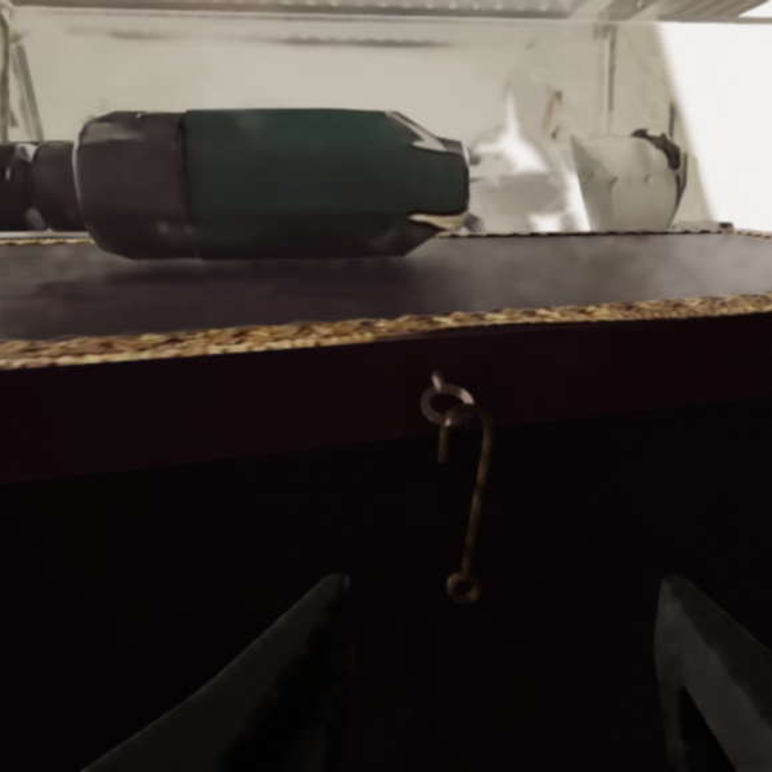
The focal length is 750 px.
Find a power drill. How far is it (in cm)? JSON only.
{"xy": [382, 209], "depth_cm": 32.6}
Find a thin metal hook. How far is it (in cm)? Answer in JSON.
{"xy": [467, 564], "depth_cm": 17.8}
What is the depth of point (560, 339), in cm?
18.8
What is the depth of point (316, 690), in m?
0.09
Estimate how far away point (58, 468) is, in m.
0.16
